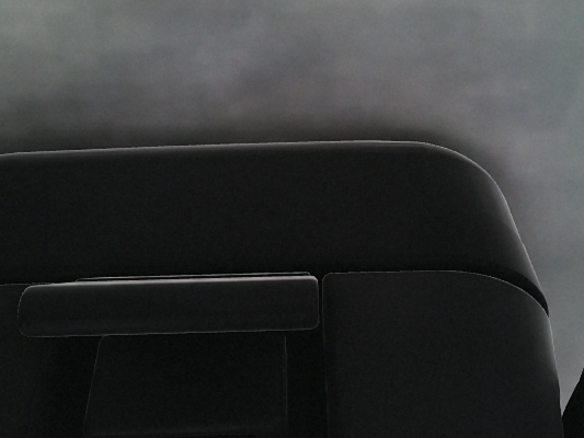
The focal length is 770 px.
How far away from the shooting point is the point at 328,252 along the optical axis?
0.300ft

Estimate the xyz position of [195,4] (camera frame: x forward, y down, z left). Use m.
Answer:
(0.097, -0.027, 0.012)

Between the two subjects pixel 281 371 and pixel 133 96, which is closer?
pixel 281 371

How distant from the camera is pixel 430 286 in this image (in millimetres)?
88

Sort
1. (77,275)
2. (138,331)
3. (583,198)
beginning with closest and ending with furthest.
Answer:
(138,331)
(77,275)
(583,198)

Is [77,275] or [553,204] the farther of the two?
[553,204]

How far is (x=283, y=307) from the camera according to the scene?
0.218ft

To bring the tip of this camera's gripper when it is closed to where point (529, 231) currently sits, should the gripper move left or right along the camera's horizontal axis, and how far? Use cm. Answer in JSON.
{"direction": "right", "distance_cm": 5.0}

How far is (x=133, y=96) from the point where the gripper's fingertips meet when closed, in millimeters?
45

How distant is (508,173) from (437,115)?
17 mm

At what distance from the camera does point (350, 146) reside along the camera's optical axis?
0.11 meters

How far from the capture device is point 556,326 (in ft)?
0.50

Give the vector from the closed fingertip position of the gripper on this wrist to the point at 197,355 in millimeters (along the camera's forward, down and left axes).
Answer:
(-18, -11, 1)

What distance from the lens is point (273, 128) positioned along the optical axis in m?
0.11

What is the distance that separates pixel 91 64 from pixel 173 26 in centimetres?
1.3

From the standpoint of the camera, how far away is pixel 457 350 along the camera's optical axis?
8.3 cm

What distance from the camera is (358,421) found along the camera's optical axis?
0.08 m

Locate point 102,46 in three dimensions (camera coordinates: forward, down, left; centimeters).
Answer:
(10.2, -2.2, 2.5)

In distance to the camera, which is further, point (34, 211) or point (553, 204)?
point (553, 204)

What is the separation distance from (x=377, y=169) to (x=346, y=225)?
0.01 metres

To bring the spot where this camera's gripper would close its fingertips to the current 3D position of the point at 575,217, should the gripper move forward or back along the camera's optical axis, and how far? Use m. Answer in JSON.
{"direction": "forward", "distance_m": 0.023}

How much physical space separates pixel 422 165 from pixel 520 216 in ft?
0.11

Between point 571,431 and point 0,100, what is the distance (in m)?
0.09

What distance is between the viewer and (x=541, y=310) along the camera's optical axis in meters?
0.09

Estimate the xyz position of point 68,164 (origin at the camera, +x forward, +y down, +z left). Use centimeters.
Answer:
(10.5, -0.7, 3.0)

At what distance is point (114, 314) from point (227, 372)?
0.073ft

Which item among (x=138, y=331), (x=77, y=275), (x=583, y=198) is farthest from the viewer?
(x=583, y=198)
